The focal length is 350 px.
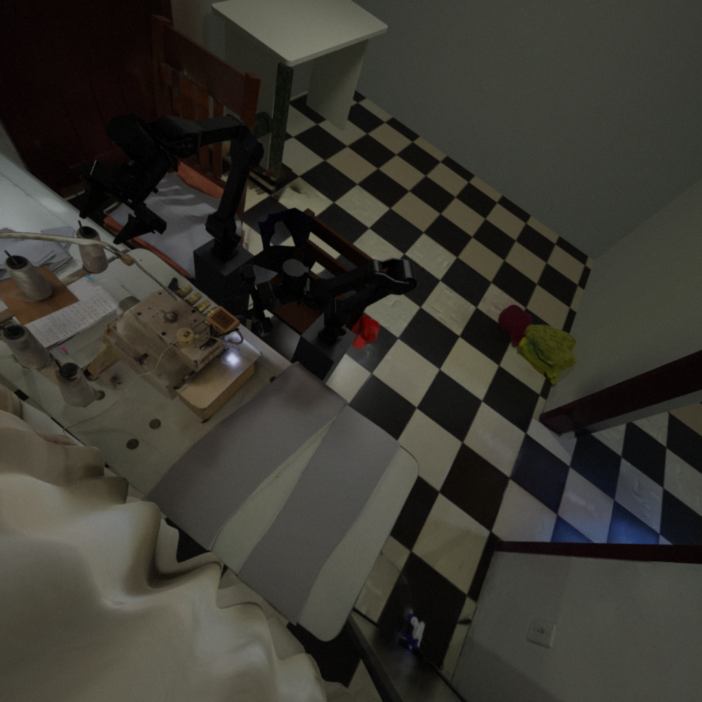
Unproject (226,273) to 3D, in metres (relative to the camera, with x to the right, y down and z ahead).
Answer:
(-0.414, -0.257, 1.172)

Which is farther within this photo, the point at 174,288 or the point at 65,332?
the point at 174,288

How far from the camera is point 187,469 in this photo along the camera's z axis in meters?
0.87

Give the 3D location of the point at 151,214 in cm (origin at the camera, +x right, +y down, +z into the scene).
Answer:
(-40.0, -27.4, 70.5)

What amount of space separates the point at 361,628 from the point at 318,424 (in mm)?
799

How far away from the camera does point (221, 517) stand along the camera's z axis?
842 mm

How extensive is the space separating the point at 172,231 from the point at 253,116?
1.807ft

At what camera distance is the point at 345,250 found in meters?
1.41

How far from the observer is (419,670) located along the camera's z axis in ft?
3.96

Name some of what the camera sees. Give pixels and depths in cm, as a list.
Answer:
- wooden chair (177,57): 121.5 cm
- beige overlock sewing machine (189,376): 84.9 cm
- thread cone (22,272): 70.8 cm

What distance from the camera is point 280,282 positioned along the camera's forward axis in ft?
5.19

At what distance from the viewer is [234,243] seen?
1.12 meters

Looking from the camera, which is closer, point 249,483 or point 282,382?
point 249,483

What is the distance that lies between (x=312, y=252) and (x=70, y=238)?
1.01m

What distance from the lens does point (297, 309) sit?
1542mm

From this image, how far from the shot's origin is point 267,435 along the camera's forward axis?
3.168 feet

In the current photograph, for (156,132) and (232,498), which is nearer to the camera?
(156,132)

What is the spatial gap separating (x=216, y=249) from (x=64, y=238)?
22.40 inches
